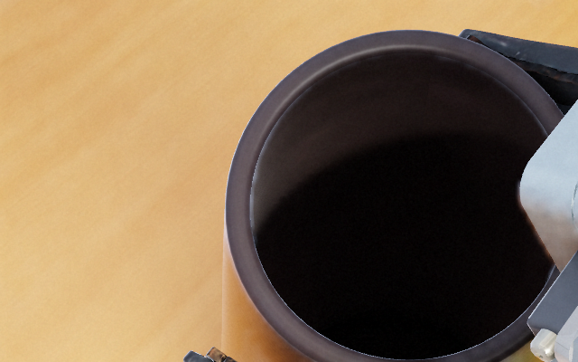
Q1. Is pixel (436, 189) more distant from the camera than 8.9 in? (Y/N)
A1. Y

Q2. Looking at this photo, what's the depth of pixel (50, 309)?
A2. The camera sees pixel (50, 309) at a depth of 22.8 in.

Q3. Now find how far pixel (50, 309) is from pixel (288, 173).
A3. Going straight from pixel (288, 173) to pixel (50, 309) covers 7.3 in.

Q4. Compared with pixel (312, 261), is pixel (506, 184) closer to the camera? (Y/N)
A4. Y

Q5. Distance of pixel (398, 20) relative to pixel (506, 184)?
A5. Straight-line distance, pixel (506, 184) to pixel (398, 20): 8.0 in.

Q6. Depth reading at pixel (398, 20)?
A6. Seen from the camera, pixel (398, 20) lies at a depth of 24.4 in.

